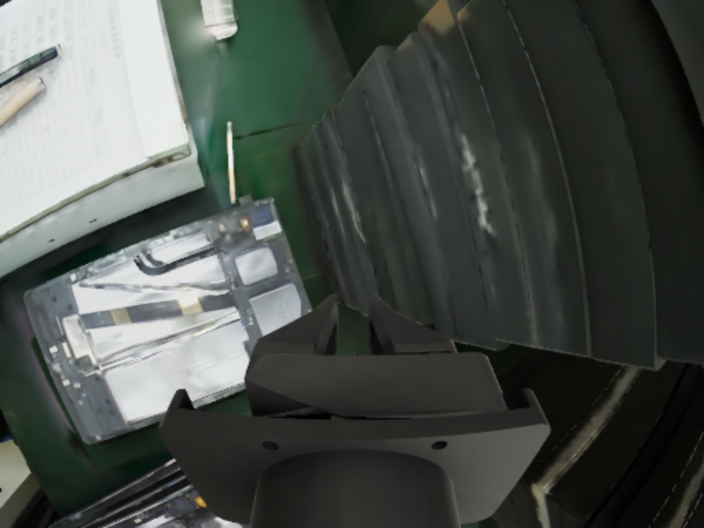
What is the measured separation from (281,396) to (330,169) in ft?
0.666

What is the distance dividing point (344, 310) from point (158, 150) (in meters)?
0.236

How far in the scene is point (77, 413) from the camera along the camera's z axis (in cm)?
23.0

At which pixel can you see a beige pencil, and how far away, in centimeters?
[17, 103], 14.6 centimeters

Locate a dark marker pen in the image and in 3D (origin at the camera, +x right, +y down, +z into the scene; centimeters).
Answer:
(17,73), at (-23.6, -13.4, 14.5)

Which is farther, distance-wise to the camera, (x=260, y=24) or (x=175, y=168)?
(x=260, y=24)

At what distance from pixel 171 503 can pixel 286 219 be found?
0.289 metres

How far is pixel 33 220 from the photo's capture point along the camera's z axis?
169 mm

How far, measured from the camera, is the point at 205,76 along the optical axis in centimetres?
31.8

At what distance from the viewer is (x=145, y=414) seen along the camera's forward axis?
256mm

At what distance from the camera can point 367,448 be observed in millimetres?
75

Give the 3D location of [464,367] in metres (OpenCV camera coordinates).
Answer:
(0.031, 0.029, 0.092)

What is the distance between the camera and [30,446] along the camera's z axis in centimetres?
23.6

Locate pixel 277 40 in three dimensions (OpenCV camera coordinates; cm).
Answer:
(-8.5, -25.4, 34.5)

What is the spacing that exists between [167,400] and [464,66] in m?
0.317

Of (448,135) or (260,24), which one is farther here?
(260,24)

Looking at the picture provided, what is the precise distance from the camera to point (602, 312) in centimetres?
9.5

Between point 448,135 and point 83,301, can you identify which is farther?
point 83,301

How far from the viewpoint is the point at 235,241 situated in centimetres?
28.8
